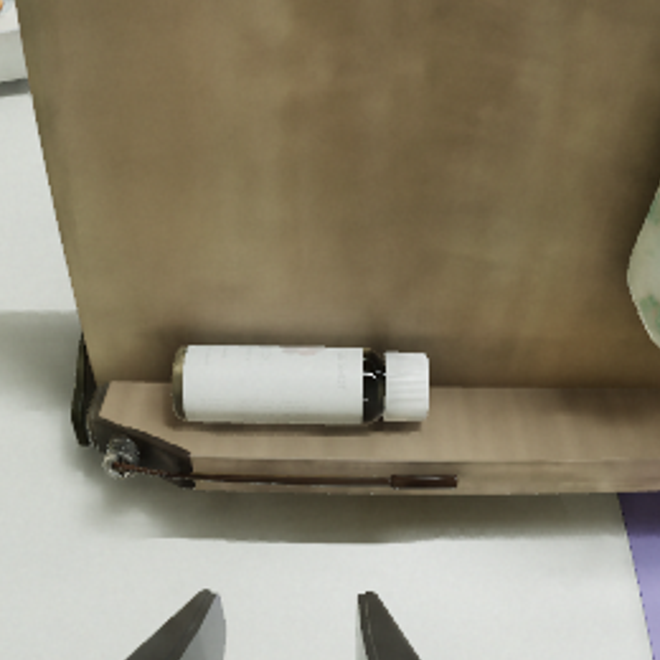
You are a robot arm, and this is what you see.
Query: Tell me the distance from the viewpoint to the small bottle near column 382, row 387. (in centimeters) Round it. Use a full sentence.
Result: From the viewpoint of this photo, the small bottle near column 382, row 387 is 24 cm away.
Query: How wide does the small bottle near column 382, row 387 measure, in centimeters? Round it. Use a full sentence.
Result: The physical width of the small bottle near column 382, row 387 comes out to 2 cm.
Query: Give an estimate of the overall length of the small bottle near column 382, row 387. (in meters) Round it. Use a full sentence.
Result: Physically, the small bottle near column 382, row 387 is about 0.08 m in length.
